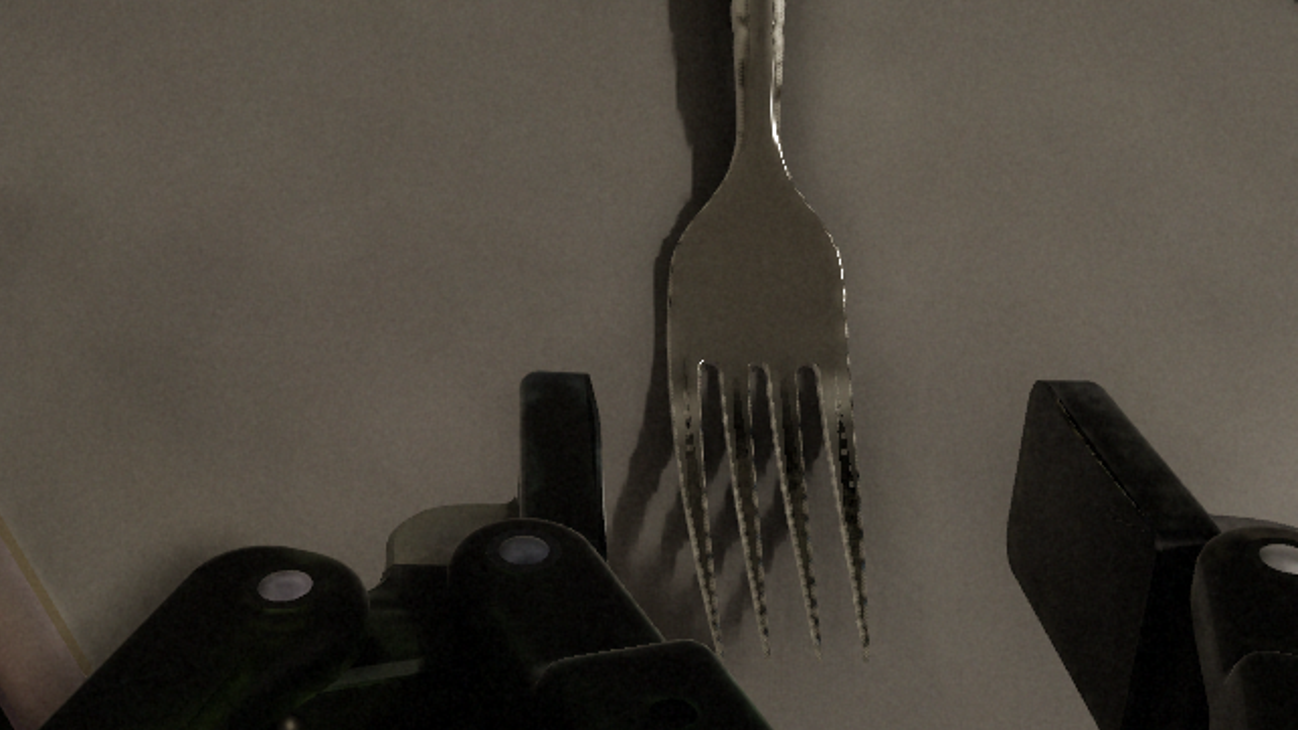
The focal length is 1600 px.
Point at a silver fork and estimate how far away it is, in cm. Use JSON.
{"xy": [791, 294], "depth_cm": 22.0}
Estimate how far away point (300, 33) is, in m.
0.232
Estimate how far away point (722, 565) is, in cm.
21.2
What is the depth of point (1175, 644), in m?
0.135
